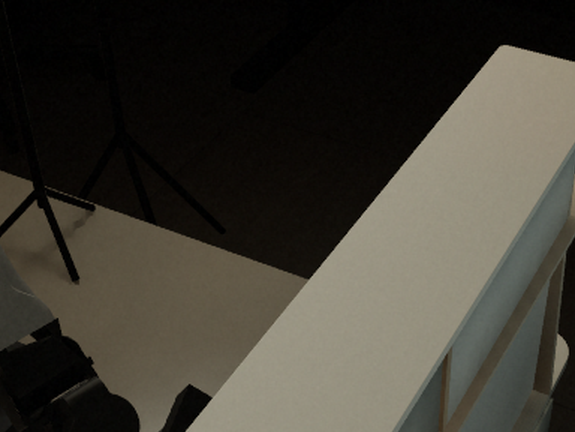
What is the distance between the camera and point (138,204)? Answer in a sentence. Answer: The z-distance from the camera to point (138,204) is 2.53 m.
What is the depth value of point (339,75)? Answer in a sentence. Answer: The depth at point (339,75) is 2.92 m.
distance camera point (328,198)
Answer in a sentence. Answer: The distance between the lens and point (328,198) is 2.52 m.
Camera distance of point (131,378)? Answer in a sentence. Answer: Relative to the camera, point (131,378) sits at a depth of 1.53 m.
